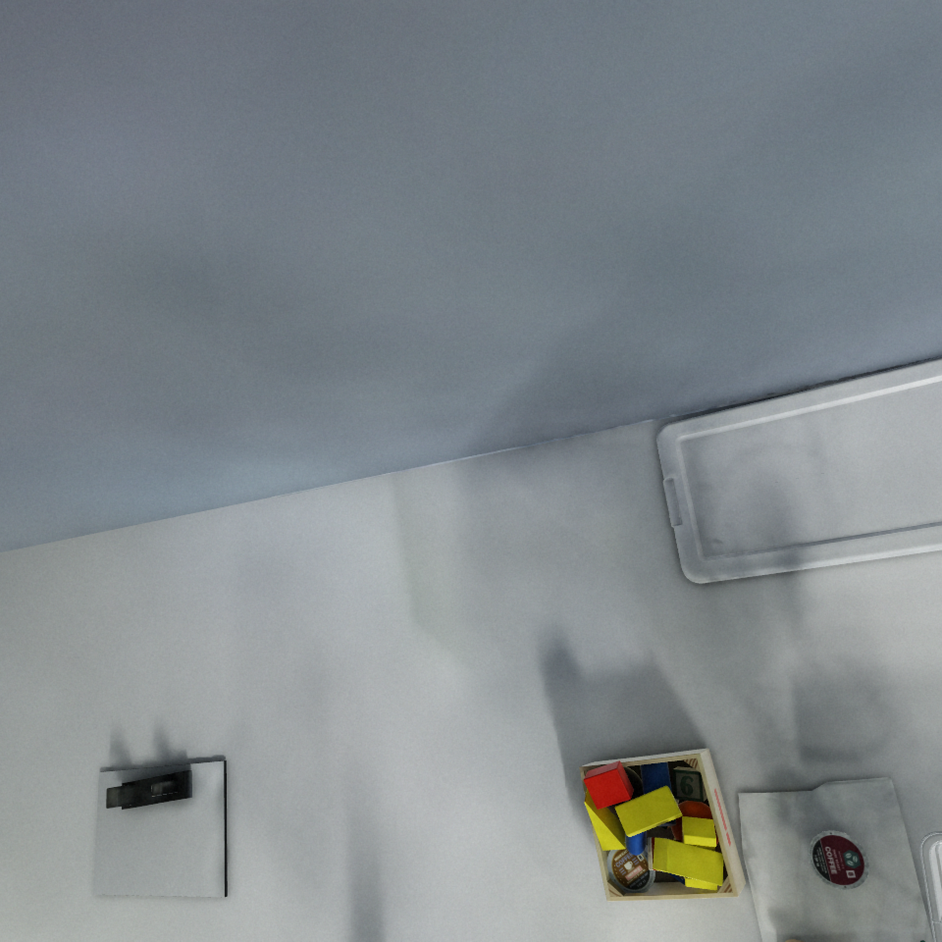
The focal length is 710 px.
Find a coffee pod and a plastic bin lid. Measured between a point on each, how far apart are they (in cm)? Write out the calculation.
Coffee pod: pixel (846, 856), depth ~ 66.9 cm
Plastic bin lid: pixel (882, 457), depth ~ 76.8 cm
Offset in the image plane ~ 39.0 cm
Depth offset = 76.8 - 66.9 = 9.9 cm
Total distance = sqrt(offset in the image plane**2 + depth offset**2) = sqrt(39.0**2 + 9.9**2) = 40.2 cm
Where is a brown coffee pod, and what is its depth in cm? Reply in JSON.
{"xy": [641, 877], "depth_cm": 74.6}
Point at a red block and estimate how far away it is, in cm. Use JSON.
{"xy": [614, 790], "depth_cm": 74.8}
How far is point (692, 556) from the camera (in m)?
0.835
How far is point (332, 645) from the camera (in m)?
1.068
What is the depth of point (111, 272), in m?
0.568
